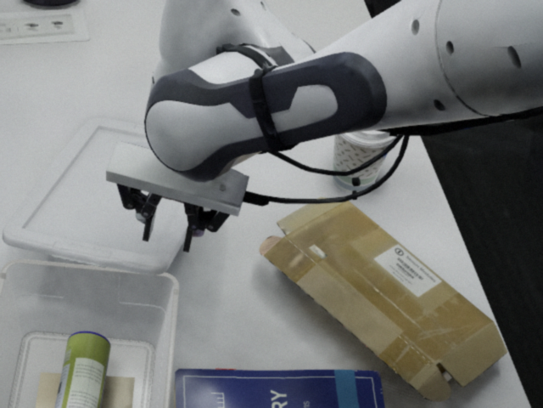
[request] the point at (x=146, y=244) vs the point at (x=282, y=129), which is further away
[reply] the point at (x=146, y=244)
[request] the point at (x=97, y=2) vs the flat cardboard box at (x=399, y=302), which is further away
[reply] the point at (x=97, y=2)
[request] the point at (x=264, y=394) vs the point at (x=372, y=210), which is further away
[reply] the point at (x=372, y=210)
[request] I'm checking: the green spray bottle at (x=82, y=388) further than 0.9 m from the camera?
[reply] yep
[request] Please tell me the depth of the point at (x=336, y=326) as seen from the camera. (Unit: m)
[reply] 1.44 m
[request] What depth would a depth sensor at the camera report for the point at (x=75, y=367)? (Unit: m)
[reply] 1.30 m
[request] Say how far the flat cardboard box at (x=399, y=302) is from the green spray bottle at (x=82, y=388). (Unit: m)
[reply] 0.39 m
